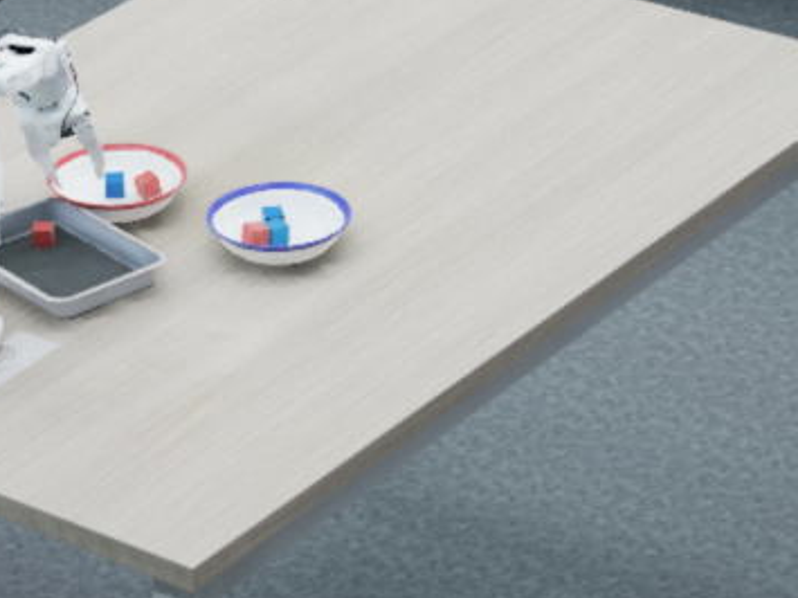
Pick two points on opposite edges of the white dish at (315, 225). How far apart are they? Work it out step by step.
Real span ~ 13.6 cm
Edges: (207, 223), (347, 223)
Apparent span = 347 - 207 = 140 px
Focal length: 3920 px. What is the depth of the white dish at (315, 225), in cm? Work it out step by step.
Depth = focal length * real span / apparent span = 3920 * 13.6 / 140 = 380.8 cm
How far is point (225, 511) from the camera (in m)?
3.38
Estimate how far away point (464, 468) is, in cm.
485.9
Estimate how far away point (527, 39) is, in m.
4.23
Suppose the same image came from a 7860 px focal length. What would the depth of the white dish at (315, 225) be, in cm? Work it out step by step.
Depth = focal length * real span / apparent span = 7860 * 13.6 / 140 = 763.5 cm
